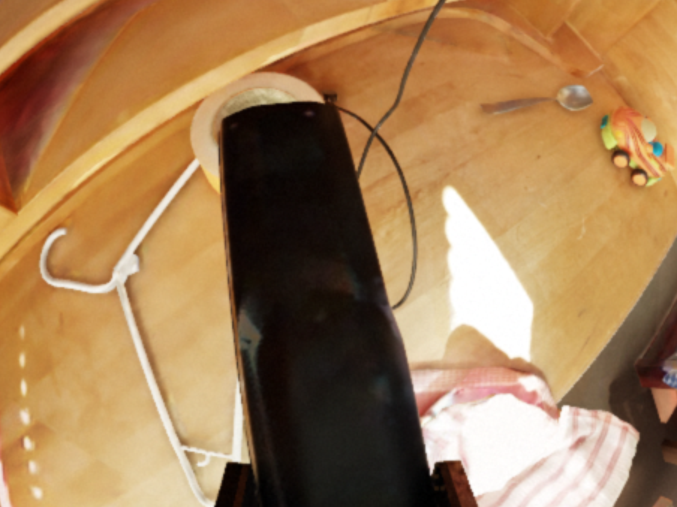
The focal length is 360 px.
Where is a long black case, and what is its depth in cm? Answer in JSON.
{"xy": [360, 403], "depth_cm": 9.0}
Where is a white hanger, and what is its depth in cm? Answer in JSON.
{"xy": [132, 260], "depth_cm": 29.1}
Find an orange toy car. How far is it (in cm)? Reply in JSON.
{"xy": [635, 132], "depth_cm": 31.2}
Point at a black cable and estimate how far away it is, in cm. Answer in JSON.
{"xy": [331, 96], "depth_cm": 30.7}
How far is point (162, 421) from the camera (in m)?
0.279
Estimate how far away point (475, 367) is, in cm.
30.9
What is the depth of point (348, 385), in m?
0.091
